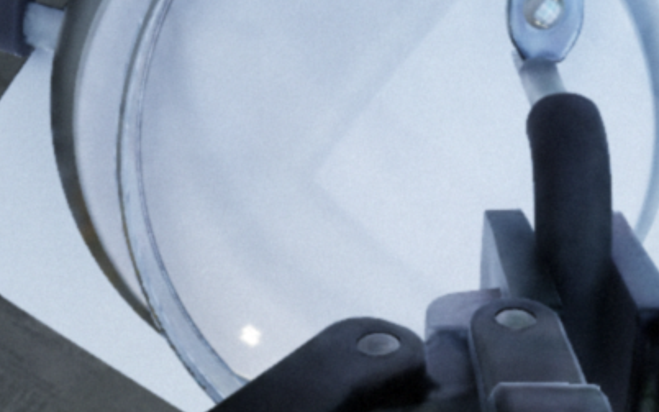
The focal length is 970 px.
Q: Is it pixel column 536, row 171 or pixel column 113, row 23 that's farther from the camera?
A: Pixel column 113, row 23
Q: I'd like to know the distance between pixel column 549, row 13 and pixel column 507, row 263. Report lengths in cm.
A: 5.2 cm
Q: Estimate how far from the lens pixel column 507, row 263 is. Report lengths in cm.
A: 14.3 cm
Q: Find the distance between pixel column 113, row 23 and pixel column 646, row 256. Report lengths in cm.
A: 13.3 cm
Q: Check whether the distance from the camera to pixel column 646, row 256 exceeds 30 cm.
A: No
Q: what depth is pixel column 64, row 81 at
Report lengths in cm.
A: 23.5 cm
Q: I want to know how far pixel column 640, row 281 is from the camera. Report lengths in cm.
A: 13.8 cm
